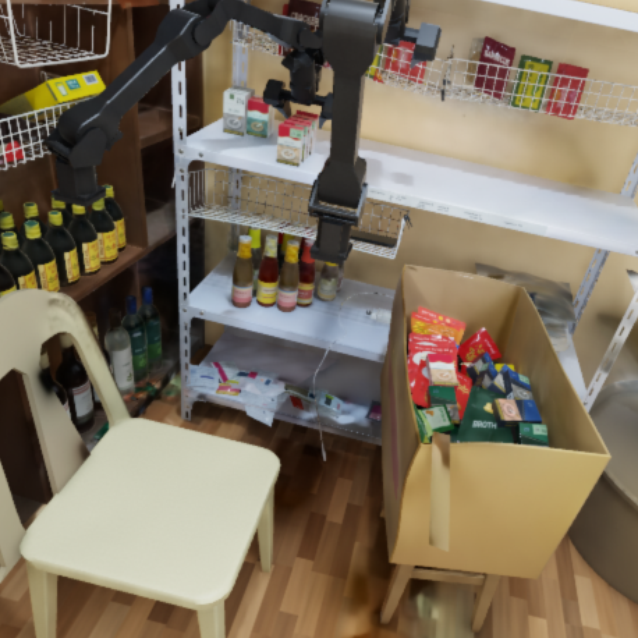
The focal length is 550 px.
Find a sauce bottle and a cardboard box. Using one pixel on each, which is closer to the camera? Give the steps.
Sauce bottle: at (284, 286), depth ~ 157.4 cm
Cardboard box: at (506, 535), depth ~ 97.9 cm
Comparison: 97.9 < 157.4
Closer to the camera: cardboard box
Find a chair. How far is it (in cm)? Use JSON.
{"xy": [198, 500], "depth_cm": 108.5}
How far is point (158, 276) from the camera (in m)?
1.988
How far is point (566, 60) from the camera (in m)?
1.447
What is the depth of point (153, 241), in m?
1.590
